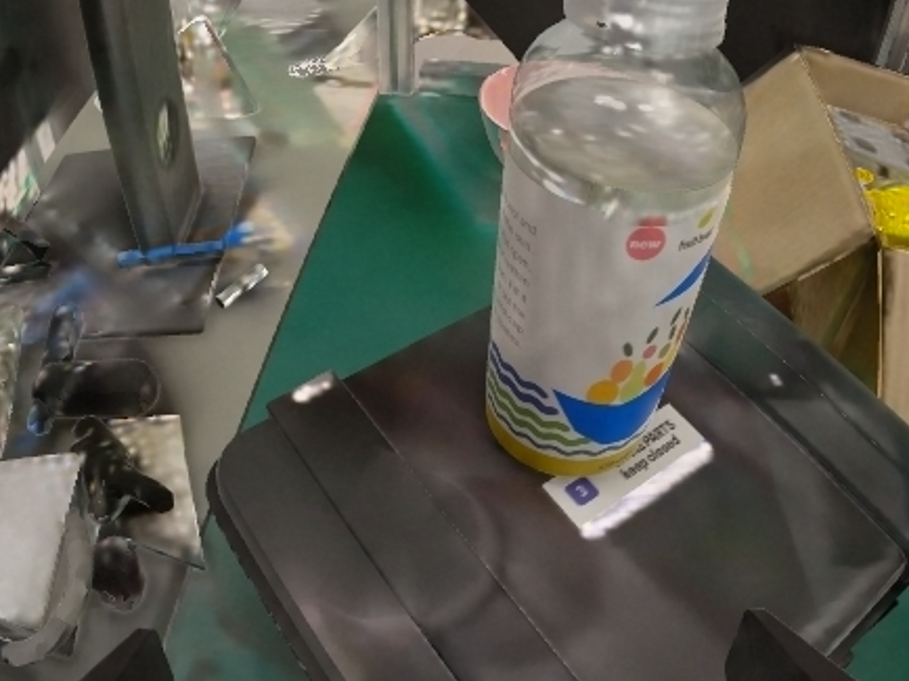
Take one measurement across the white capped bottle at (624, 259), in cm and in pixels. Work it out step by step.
Physical span ≈ 6.1 cm
Edge pixels: (498, 233), (703, 276)
Apparent span = √((703 − 498)² + (276 − 233)²) = 209 px
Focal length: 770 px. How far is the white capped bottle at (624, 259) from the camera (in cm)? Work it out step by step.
Distance = focal length × physical span ÷ apparent span = 770 × 6.1 ÷ 209 = 22.5 cm
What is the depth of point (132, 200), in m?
0.486
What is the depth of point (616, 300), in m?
0.207
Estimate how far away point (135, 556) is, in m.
0.369
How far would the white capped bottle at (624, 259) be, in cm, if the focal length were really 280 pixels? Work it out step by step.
Distance = focal length × physical span ÷ apparent span = 280 × 6.1 ÷ 209 = 8.2 cm
